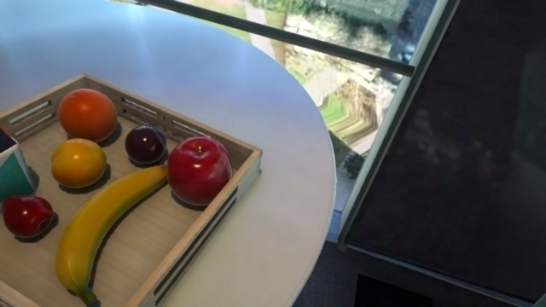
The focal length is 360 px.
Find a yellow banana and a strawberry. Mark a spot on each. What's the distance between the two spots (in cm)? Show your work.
Yellow banana: pixel (66, 258), depth: about 32.8 cm
Strawberry: pixel (35, 213), depth: about 35.3 cm
Gap in the image plane: about 5.9 cm
Depth gap = 35.3 - 32.8 = 2.5 cm
Distance = sqrt(gap in the image plane^2 + depth gap^2) = sqrt(5.9^2 + 2.5^2) = 6.4 cm
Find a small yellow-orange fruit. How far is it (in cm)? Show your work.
Location: (86, 160)
Opposite edges: (78, 138), (78, 187)
Span in the image = 187 - 138 = 49 px
Actual span: about 5.7 cm
Distance from the camera = focal length * actual span / span in the image = 360 * 5.7 / 49 = 41.9 cm
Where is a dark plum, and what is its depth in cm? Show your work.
Location: (147, 151)
Opposite edges: (124, 144), (166, 144)
Span in the image = 166 - 124 = 42 px
Actual span: about 5.0 cm
Distance from the camera = focal length * actual span / span in the image = 360 * 5.0 / 42 = 42.9 cm
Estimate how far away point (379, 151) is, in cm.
134.9
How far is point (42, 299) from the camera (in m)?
0.330
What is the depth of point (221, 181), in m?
0.406
